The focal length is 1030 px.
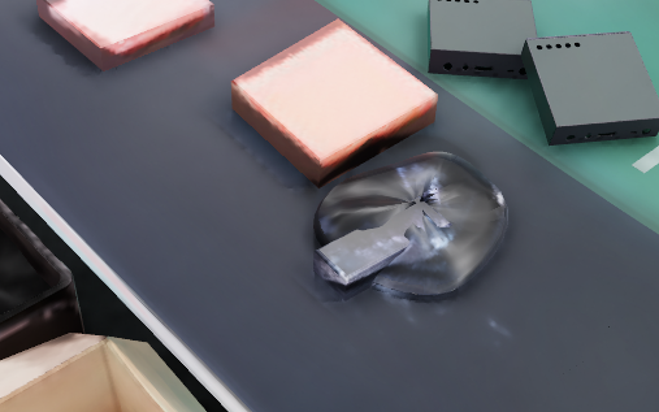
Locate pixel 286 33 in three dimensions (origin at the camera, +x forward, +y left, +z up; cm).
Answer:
(105.9, 4.4, 17.7)

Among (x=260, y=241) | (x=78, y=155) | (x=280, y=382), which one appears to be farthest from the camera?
(x=78, y=155)

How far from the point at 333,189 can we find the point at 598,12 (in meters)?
0.423

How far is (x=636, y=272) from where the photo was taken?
83.0cm

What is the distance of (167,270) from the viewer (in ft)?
2.674

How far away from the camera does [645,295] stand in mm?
811

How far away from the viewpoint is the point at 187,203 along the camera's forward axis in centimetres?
87.2

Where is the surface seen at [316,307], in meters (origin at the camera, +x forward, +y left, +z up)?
(0.792, 0.010, -0.078)

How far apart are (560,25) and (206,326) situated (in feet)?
1.776

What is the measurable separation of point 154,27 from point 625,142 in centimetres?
46.4

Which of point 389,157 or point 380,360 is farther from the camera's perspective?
point 389,157

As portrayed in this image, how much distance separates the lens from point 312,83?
3.094ft

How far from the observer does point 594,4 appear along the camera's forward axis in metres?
1.122

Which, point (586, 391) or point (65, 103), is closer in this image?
point (586, 391)

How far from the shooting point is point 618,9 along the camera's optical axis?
1.116m

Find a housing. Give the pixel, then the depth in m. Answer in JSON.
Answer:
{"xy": [571, 98], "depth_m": 0.939}

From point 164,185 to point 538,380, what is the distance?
0.356 m

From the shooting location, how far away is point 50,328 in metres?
1.159
